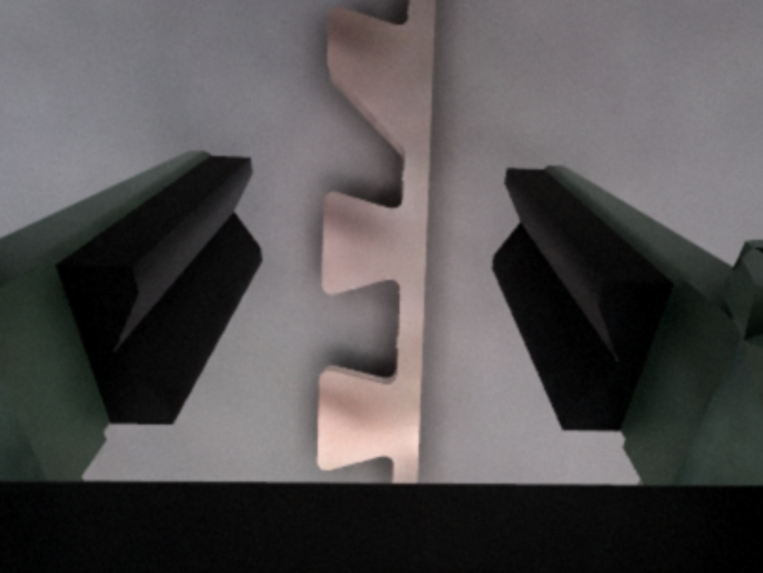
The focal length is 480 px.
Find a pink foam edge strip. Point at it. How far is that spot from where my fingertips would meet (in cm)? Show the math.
Where the fingertips would meet: at (379, 211), depth ≈ 10.0 cm
Pink foam edge strip: at (385, 242), depth ≈ 12.7 cm
Ahead = object depth − fingertip depth = 12.7 − 10.0 = 2.7 cm
Right of the fingertips ≈ 0.0 cm
Down from the fingertips ≈ 0.2 cm
Distance = √(ahead² + right² + down²) = √(2.7² + 0.0² + 0.2²) = 2.7 cm
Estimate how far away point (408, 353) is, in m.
0.13
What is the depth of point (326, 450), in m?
0.13
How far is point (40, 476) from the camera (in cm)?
4.8
